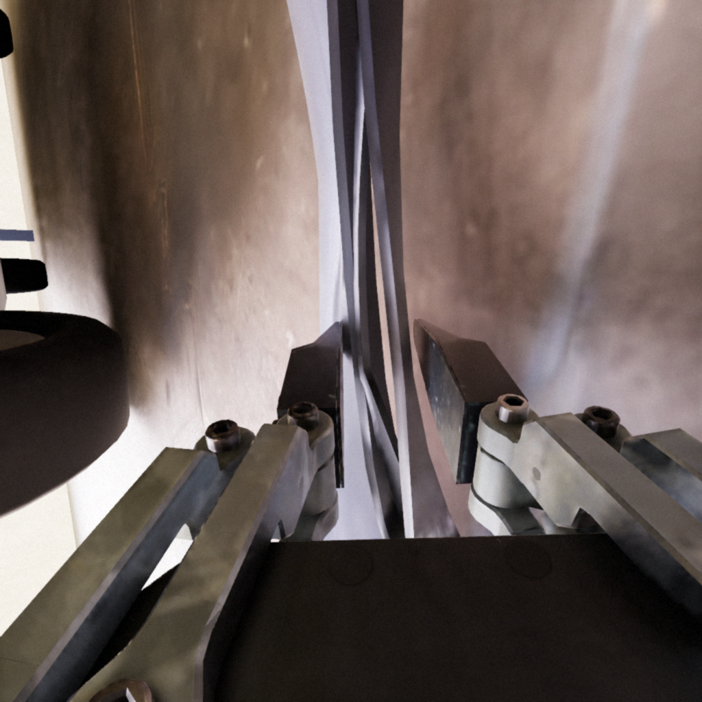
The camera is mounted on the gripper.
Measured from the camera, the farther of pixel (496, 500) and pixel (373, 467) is pixel (373, 467).
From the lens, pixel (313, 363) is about 4 inches away.
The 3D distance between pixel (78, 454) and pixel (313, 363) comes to 24 inches.
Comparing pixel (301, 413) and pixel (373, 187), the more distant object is pixel (373, 187).
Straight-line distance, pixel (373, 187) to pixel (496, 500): 3 inches.
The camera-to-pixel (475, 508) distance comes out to 3 inches.
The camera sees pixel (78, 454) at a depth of 22 inches.
